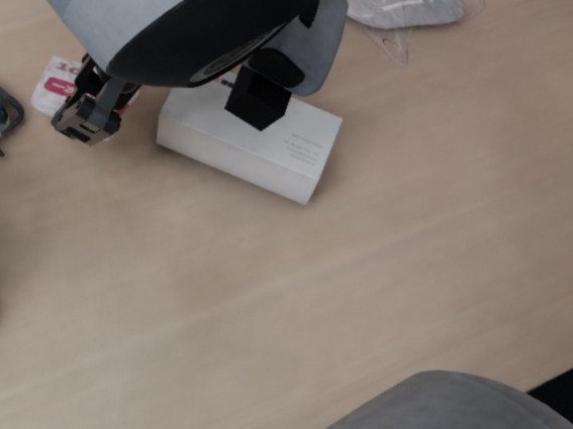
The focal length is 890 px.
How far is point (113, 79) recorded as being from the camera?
0.51m

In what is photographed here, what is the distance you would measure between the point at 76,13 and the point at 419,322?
424mm

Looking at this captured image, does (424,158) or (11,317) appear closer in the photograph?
(11,317)

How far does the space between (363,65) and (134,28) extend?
18.63 inches

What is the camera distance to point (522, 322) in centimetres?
69.0

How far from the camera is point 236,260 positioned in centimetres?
66.6

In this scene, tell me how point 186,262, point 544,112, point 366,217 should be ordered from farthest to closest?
point 544,112
point 366,217
point 186,262

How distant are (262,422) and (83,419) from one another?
0.12m

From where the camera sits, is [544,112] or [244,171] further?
[544,112]

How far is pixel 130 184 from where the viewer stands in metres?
0.68

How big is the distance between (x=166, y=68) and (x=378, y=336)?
382 mm

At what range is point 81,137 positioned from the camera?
545 mm

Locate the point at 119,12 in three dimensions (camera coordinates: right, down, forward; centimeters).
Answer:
(-5.8, -7.0, 30.9)

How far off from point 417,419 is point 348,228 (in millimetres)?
453

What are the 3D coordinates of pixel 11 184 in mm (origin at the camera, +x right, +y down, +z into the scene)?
(-205, -23, 657)

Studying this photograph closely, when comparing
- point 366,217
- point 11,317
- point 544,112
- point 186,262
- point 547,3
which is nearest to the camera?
point 11,317

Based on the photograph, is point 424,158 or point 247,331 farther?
point 424,158

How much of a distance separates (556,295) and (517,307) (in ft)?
0.12

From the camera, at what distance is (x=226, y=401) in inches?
24.43

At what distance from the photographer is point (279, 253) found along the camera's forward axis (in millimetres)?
675

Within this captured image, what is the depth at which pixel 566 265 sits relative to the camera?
0.72m

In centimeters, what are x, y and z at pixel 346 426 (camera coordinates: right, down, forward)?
(1.7, 6.1, 25.5)

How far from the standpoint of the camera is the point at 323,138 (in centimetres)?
67.1
